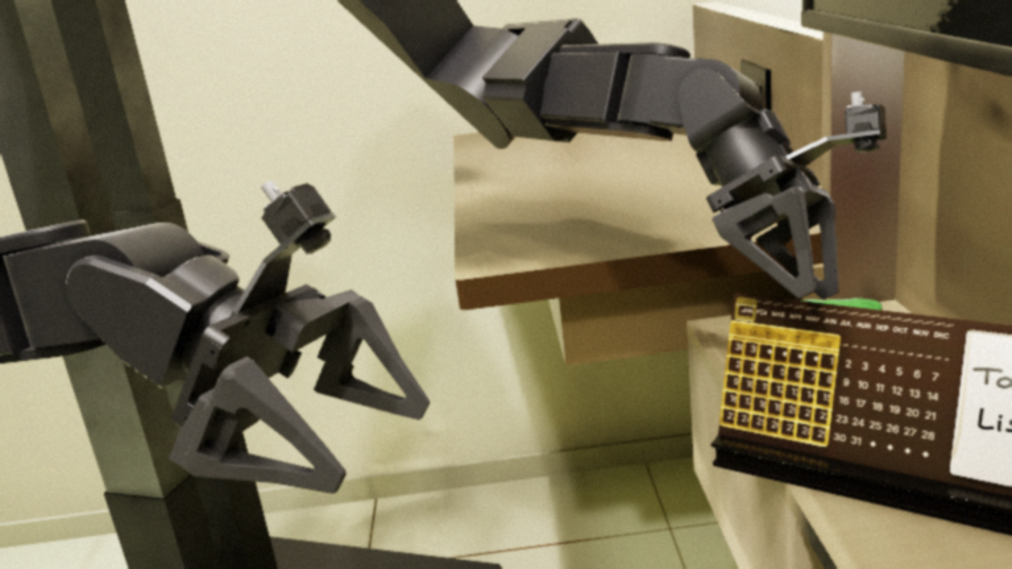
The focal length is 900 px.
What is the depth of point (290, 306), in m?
0.519
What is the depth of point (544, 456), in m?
1.962
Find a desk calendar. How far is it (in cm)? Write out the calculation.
Pixel: (932, 423)
Edges: (859, 500), (888, 311)
Apparent size = √((888 − 859)² + (500 − 311)²) = 191 px
True size ≈ 14.3 cm
Distance = focal length × true size ÷ apparent size = 900 × 14.3 ÷ 191 = 67.4 cm
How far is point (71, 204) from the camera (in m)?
0.834
